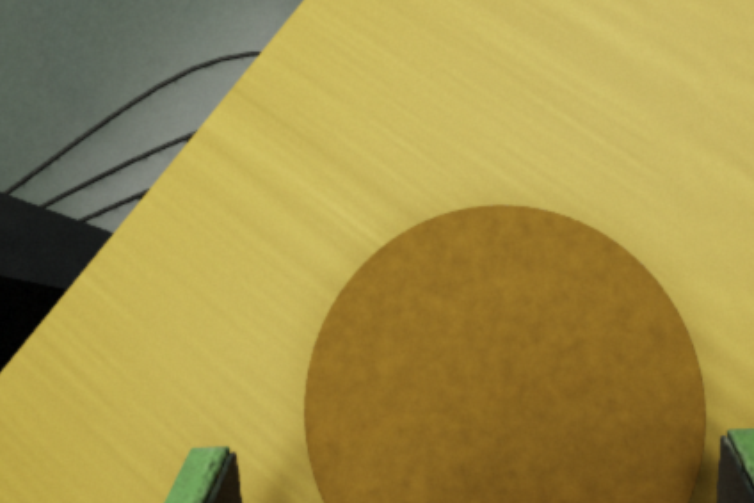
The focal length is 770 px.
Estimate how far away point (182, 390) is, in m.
0.183
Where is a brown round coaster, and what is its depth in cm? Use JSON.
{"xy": [495, 502], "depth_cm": 16.5}
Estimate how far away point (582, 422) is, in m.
0.168
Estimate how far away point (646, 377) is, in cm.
16.9
